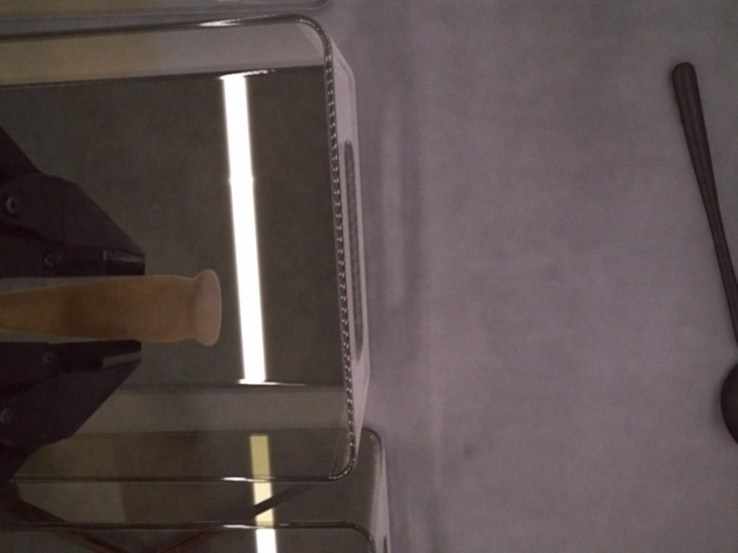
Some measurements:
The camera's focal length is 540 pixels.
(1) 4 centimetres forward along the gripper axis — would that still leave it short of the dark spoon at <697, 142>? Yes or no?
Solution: yes
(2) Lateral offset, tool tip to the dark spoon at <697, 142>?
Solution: About 211 millimetres right.
